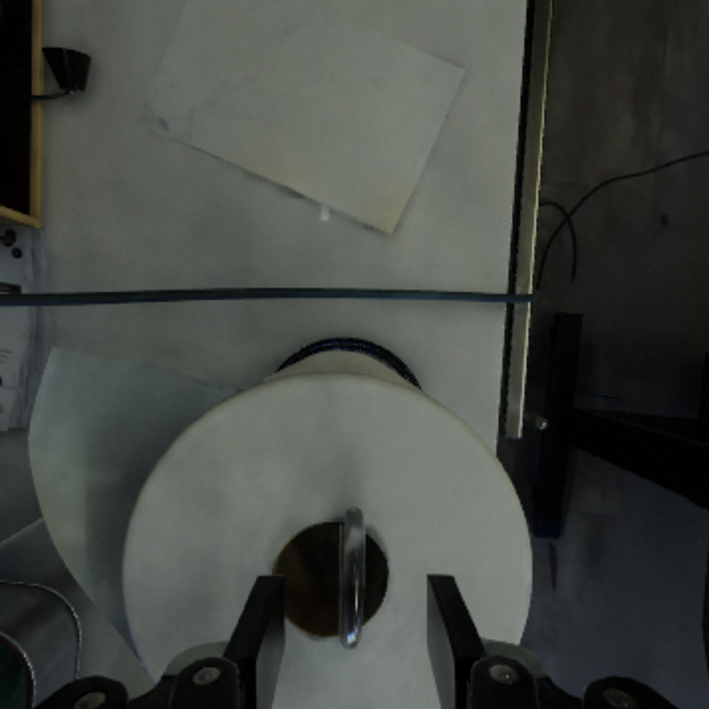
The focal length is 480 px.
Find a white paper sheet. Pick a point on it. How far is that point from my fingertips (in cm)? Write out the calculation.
Where the fingertips would meet: at (355, 608), depth: about 13.5 cm
White paper sheet: at (241, 38), depth: about 46.9 cm
Forward = object depth - fingertip depth = 46.9 - 13.5 = 33.4 cm
Right of the fingertips: about -11.2 cm
Down from the fingertips: about -38.3 cm
Total distance = sqrt(forward^2 + right^2 + down^2) = sqrt(33.4^2 + (-11.2)^2 + (-38.3)^2) = 52.0 cm
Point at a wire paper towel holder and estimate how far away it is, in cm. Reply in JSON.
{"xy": [352, 602], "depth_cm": 13.6}
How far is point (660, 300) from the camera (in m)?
1.365
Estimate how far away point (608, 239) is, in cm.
135.4
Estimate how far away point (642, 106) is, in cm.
134.0
